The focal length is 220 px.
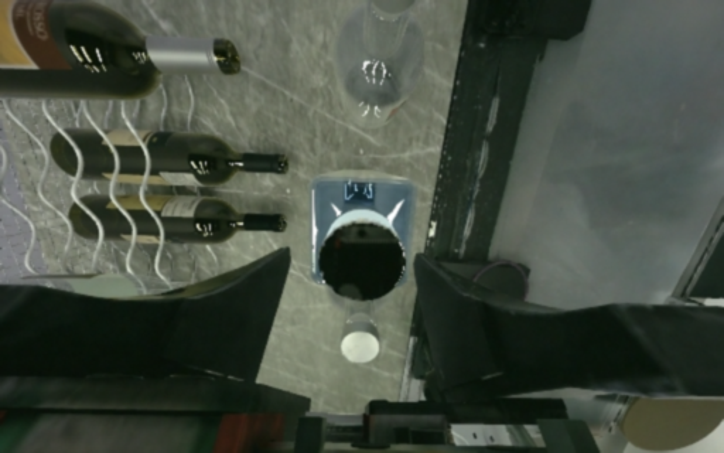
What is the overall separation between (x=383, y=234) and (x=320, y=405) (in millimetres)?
609

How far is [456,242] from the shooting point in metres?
0.412

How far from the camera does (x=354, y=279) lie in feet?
0.281

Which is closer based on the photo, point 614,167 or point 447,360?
point 447,360

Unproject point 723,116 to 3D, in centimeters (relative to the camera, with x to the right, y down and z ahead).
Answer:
(60.8, -18.4, 37.2)

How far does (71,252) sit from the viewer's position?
0.407 meters

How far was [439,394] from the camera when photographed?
30.7 centimetres

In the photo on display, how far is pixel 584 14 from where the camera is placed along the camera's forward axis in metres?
0.302

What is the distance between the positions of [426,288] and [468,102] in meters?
0.349

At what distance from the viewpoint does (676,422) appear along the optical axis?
3.198ft

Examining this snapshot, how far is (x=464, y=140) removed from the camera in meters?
0.365

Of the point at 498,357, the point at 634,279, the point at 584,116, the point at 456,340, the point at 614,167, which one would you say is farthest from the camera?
the point at 634,279

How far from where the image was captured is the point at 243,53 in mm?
330

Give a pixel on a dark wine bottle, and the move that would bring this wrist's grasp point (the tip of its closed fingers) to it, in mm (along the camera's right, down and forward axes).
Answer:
(194, 166), offset (-215, -94, 148)

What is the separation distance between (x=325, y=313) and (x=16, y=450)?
0.454 meters

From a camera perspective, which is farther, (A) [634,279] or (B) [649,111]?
(A) [634,279]

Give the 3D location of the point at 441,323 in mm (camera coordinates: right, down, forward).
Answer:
(38, 46, 104)

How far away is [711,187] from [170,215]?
3.008ft

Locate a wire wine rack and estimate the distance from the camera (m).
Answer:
(64, 256), 0.286 m
